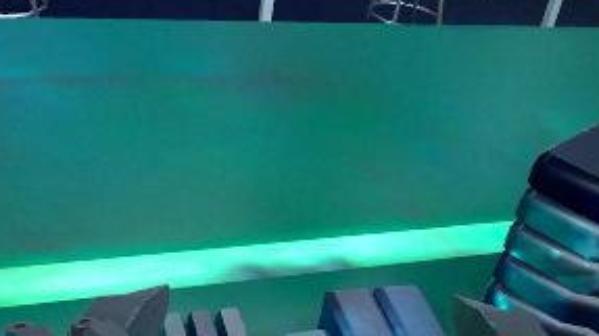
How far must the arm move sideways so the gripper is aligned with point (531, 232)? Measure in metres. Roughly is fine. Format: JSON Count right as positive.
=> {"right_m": 0.14}
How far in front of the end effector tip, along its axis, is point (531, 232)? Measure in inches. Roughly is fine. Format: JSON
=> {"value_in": 9}
